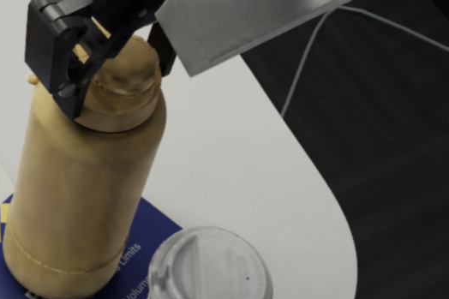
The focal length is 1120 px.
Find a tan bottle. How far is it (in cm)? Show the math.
Position in the image: (88, 212)
Edges: (17, 175), (139, 200)
Size in pixels = sqrt((139 - 17)^2 + (200 - 175)^2) = 125 px
Actual size ≈ 8.8 cm
Distance = focal length * actual size / size in pixels = 1120 * 8.8 / 125 = 78.8 cm
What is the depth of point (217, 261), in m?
0.788
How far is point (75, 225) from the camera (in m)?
0.781
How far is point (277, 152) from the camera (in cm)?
107.6
